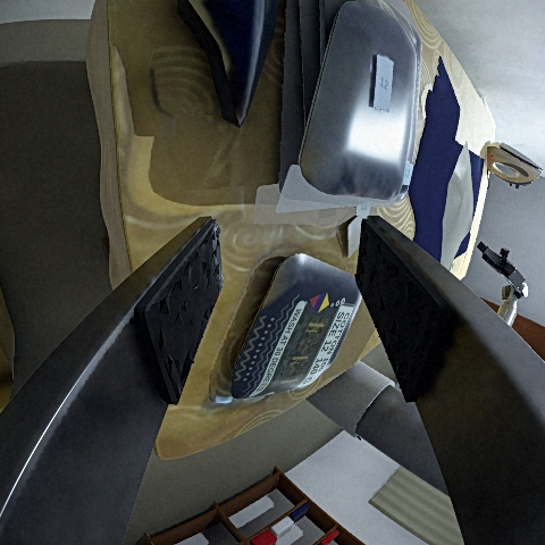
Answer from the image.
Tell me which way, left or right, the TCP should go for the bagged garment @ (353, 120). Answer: Right
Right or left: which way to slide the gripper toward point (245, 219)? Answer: Left
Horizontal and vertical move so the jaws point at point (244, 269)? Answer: Left: 4.4 cm; down: 9.3 cm
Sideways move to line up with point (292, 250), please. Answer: Right: 0.6 cm
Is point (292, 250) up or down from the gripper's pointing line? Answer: Down
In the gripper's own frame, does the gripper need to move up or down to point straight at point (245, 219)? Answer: Down
